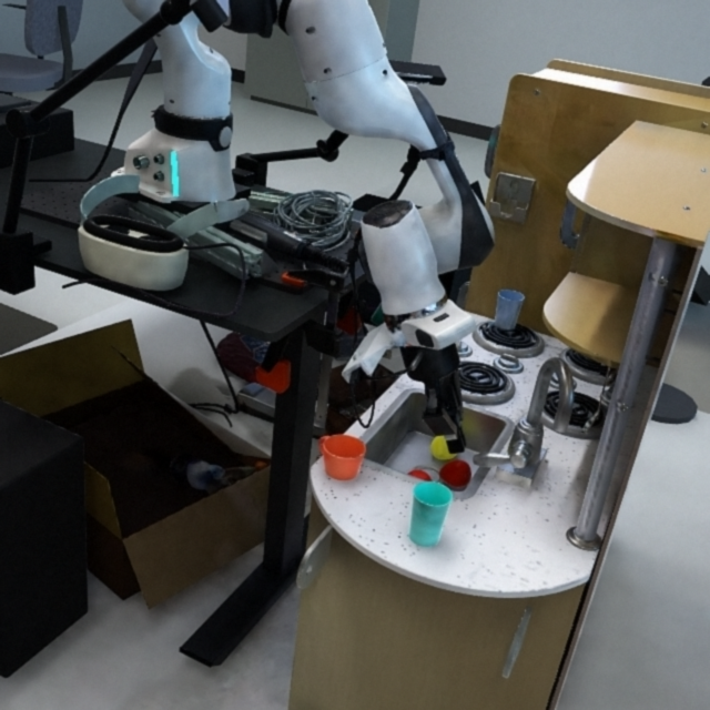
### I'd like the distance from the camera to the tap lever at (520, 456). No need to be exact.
1.2 meters

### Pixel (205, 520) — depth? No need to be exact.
1.7 meters

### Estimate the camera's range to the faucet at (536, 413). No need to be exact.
1.2 meters

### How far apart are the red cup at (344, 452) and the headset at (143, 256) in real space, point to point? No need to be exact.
0.4 meters

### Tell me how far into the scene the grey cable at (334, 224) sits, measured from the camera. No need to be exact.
1.5 meters

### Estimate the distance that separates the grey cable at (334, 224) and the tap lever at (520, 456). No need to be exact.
0.6 meters

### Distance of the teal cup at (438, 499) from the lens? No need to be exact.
1.1 meters

